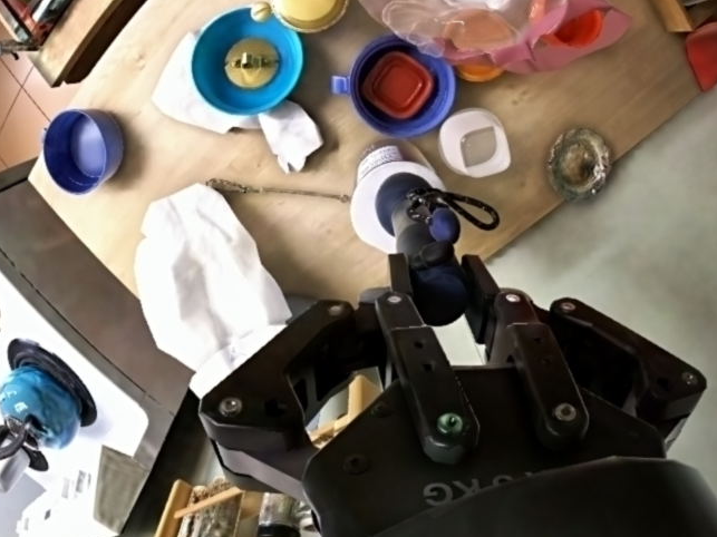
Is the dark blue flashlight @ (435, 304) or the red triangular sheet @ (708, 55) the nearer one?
The dark blue flashlight
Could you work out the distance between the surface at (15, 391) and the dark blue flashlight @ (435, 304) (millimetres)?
798 mm
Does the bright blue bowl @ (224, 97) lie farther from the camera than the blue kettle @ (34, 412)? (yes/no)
No
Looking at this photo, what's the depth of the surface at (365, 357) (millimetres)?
125 mm
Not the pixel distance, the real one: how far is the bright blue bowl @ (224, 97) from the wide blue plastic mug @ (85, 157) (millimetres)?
228 mm
